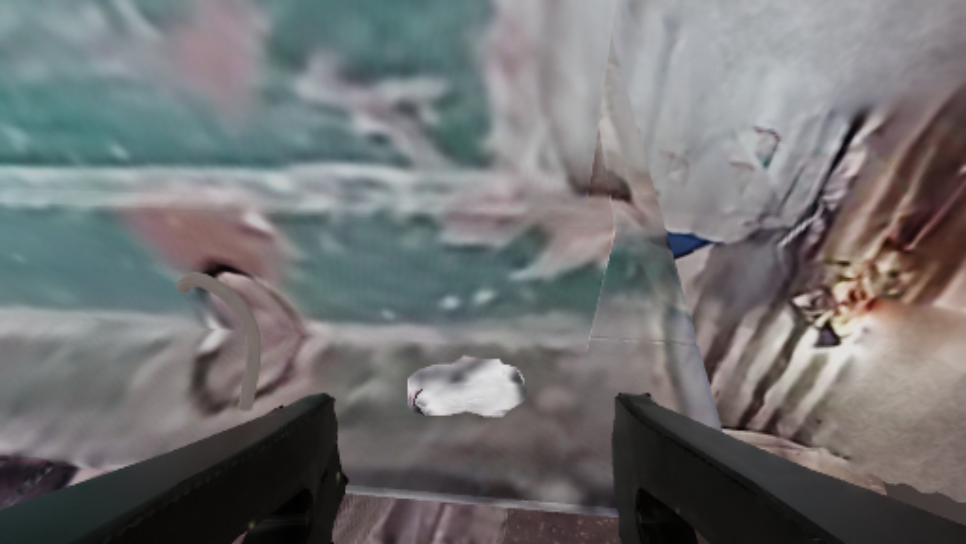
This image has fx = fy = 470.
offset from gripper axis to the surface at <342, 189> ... 3 cm left / 3 cm up.
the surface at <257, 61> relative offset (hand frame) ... 4 cm left / 6 cm up / 3 cm forward.
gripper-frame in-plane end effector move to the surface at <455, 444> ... 1 cm left / 3 cm down.
